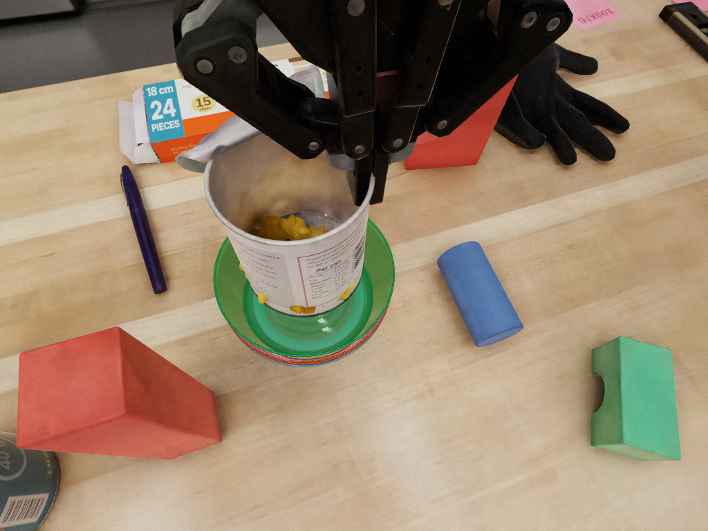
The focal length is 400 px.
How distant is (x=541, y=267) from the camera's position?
352 millimetres

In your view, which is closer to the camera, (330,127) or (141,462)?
(330,127)

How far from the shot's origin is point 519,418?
0.29 meters

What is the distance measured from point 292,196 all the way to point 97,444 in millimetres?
162

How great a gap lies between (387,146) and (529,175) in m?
0.29

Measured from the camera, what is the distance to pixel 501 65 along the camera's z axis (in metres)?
0.14

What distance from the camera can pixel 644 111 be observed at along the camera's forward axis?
1.471 feet

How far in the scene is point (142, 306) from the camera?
321 mm

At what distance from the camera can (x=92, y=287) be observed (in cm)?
32.7

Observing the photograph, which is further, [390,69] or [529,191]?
[529,191]

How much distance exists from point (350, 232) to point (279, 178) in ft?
0.26

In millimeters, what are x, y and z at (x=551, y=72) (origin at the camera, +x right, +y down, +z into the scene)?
(218, -212, 437)

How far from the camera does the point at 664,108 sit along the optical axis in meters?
0.45

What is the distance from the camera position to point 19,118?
0.41 m

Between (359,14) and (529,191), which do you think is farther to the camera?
(529,191)

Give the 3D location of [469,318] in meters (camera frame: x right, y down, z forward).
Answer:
(0.088, 0.040, 0.300)

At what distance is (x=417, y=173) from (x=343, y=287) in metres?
0.21

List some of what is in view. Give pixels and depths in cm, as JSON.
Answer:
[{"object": "dark purple marker", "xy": [154, 273], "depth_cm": 32.4}, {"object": "blue cylinder", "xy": [489, 303], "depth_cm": 29.3}, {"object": "red upright block", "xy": [108, 415], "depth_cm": 14.5}, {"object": "green block", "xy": [648, 394], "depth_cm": 26.8}, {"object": "black glove", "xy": [550, 114], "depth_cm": 42.0}]
